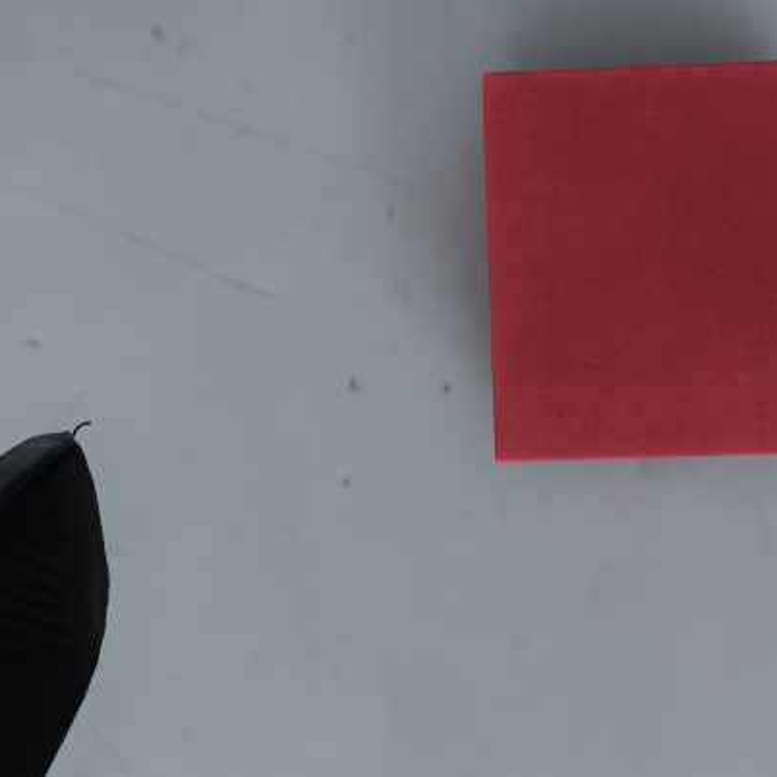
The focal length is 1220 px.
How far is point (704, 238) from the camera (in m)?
0.15
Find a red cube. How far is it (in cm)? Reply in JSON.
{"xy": [752, 306], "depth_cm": 15.4}
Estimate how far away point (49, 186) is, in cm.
20.9
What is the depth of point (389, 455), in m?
0.21
